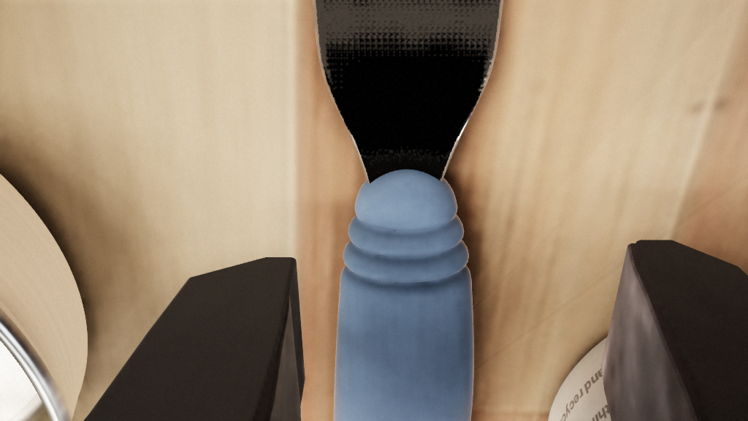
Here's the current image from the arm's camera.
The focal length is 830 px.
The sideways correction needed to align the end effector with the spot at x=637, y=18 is 2.5 cm right.
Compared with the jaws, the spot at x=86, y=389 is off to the left.
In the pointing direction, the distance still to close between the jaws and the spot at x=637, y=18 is 2.8 cm.
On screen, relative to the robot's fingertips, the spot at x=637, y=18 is higher.
